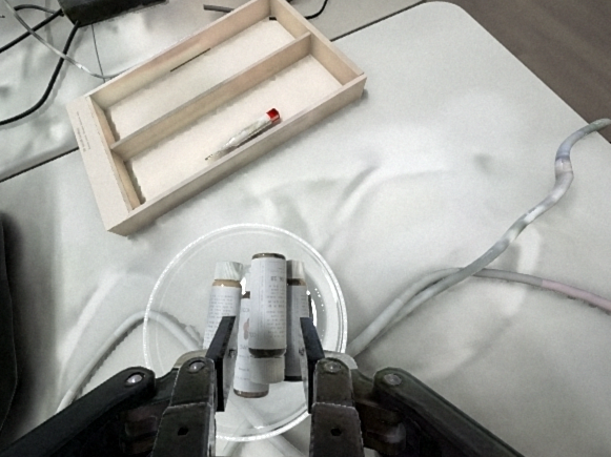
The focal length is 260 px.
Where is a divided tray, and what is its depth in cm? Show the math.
Pixel: (139, 157)
Edge pixels: (87, 175), (326, 38)
Apparent size = √((326 − 87)² + (175 − 38)²) = 275 px
Real size ≈ 29.4 cm
Depth = focal length × real size ÷ apparent size = 260 × 29.4 ÷ 275 = 27.8 cm
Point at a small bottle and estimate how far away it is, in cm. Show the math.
Pixel: (262, 320)
Edge pixels: (249, 318), (286, 318)
Apparent size = 286 − 249 = 37 px
Real size ≈ 2.3 cm
Depth = focal length × real size ÷ apparent size = 260 × 2.3 ÷ 37 = 16.2 cm
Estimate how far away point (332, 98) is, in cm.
26.0
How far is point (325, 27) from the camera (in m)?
0.331
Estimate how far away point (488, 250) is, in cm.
20.7
